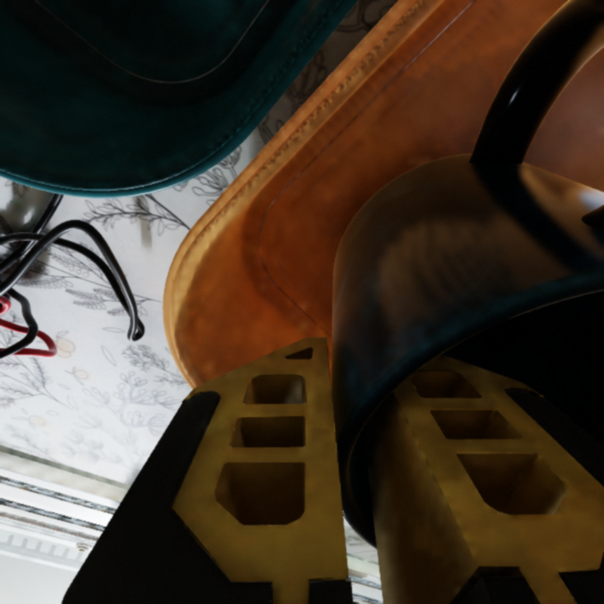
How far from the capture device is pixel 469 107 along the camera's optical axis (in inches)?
5.11

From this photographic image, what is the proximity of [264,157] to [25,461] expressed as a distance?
29.9 cm

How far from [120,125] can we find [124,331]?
111 millimetres

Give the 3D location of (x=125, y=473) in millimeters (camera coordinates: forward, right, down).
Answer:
(256, -118, 115)

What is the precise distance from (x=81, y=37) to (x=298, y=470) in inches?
5.66

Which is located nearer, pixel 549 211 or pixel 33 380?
pixel 549 211

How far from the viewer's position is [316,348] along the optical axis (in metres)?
0.084

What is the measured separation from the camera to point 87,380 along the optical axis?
209mm

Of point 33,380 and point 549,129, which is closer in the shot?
point 549,129

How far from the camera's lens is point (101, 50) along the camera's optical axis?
0.122 metres

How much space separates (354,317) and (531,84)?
0.063 meters

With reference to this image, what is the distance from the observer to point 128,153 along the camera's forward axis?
9.3 cm

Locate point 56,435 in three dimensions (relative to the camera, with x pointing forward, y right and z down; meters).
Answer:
(0.235, -0.152, 0.083)

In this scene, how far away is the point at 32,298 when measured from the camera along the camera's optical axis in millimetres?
180

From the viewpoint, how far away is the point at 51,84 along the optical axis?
0.107 m

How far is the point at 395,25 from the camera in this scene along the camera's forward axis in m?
0.067

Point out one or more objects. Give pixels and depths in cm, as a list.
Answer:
- red cable (53,348): 17.1 cm
- black cable (128,302): 15.2 cm

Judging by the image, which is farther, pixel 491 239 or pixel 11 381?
pixel 11 381
